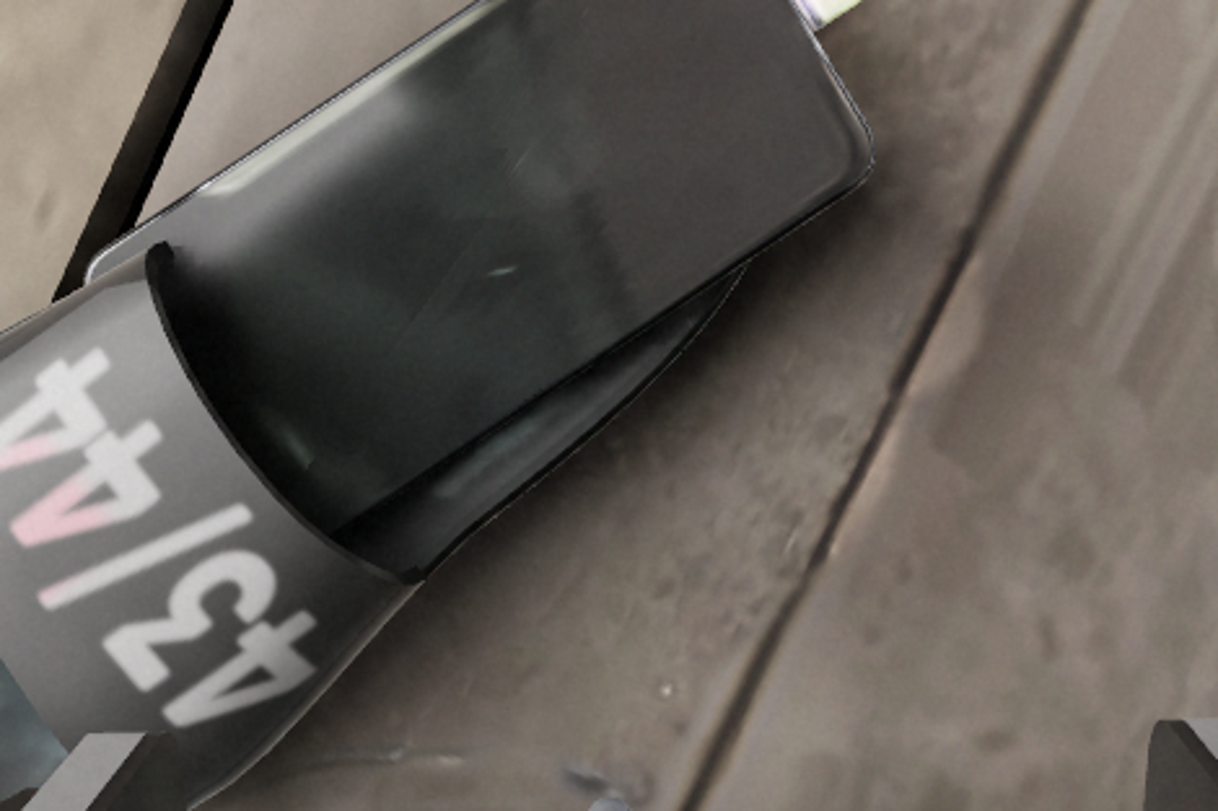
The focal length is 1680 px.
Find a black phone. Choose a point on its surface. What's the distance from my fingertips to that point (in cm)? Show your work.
Where the fingertips would meet: at (663, 798), depth ≈ 15.6 cm
Black phone: at (610, 143), depth ≈ 33.4 cm
Forward = object depth − fingertip depth = 33.4 − 15.6 = 17.8 cm
Right of the fingertips ≈ -0.7 cm
Down from the fingertips ≈ -11.0 cm
Distance = √(forward² + right² + down²) = √(17.8² + (-0.7)² + (-11.0)²) = 20.9 cm
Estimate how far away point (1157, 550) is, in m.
0.395
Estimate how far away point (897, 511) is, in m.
0.386
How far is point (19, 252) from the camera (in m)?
0.357
